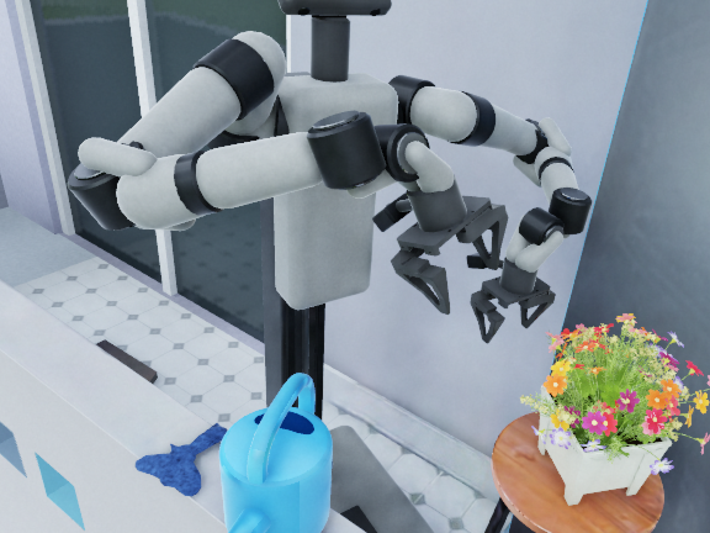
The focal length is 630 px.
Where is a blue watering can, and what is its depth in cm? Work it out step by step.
Position in the image: (281, 481)
Edge pixels: (219, 452), (332, 452)
Size in pixels = 332 − 219 = 113 px
Real size ≈ 13.0 cm
Depth = focal length × real size / size in pixels = 630 × 13.0 / 113 = 72.5 cm
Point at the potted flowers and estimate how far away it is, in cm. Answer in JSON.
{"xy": [588, 426], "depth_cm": 88.9}
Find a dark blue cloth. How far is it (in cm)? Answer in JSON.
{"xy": [170, 474], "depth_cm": 84.4}
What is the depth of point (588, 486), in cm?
101.7
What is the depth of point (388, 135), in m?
0.619
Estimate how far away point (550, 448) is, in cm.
108.6
